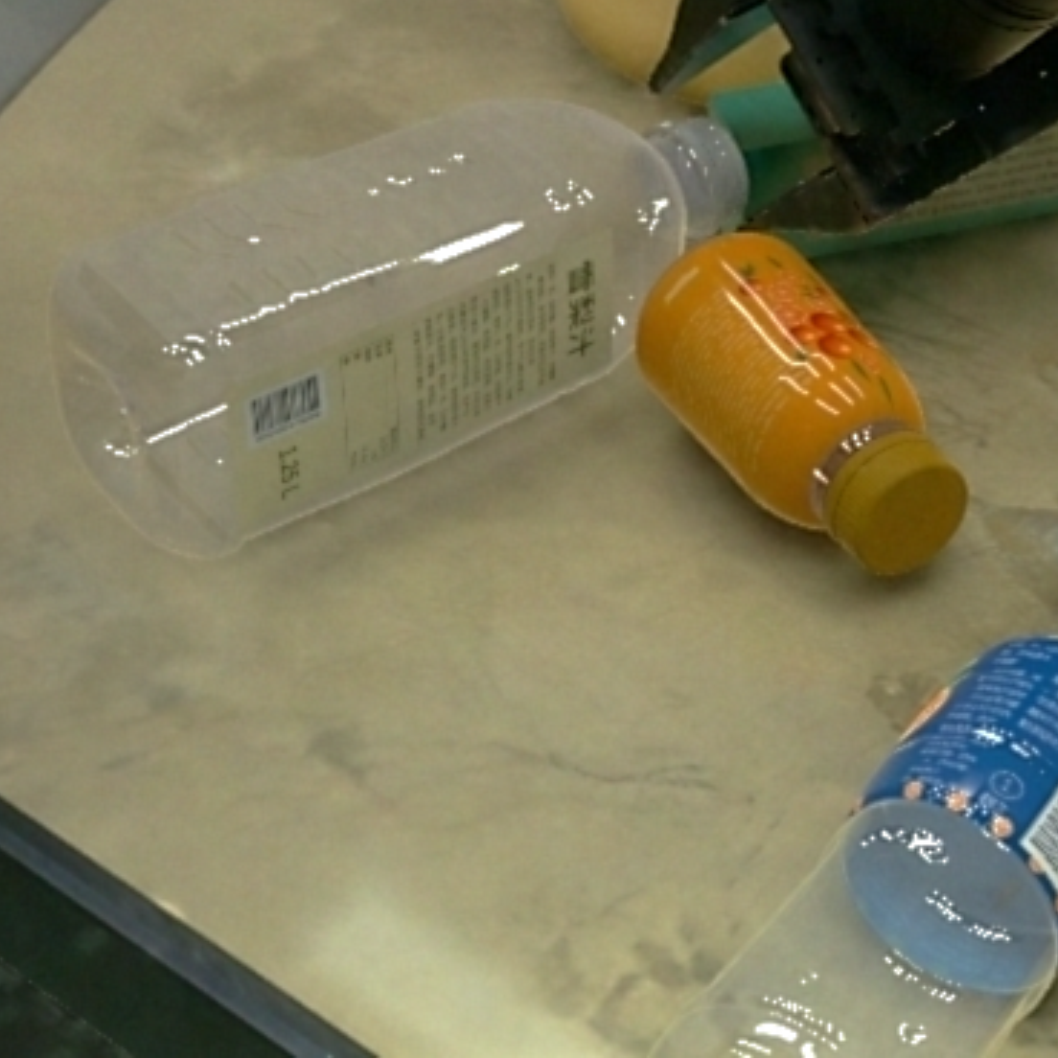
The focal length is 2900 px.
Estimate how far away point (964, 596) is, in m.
0.856
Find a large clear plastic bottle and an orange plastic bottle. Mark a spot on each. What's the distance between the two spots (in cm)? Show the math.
Large clear plastic bottle: at (219, 349), depth ≈ 83.2 cm
Orange plastic bottle: at (740, 303), depth ≈ 87.3 cm
Difference across the image ≈ 15.0 cm
Depth difference = 87.3 - 83.2 = 4.1 cm
Distance = √(difference across the image² + depth difference²) = √(15.0² + 4.1²) = 15.6 cm
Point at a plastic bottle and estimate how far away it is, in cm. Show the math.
Pixel: (958, 878)
Edges: (851, 808), (1056, 974)
Size in the image = √((1056 - 851)² + (974 - 808)²) = 264 px
Actual size ≈ 6.3 cm
Distance from the camera = focal length · actual size / size in the image = 2900 · 6.3 / 264 = 69.2 cm
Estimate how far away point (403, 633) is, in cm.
84.5
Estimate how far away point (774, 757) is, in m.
0.801
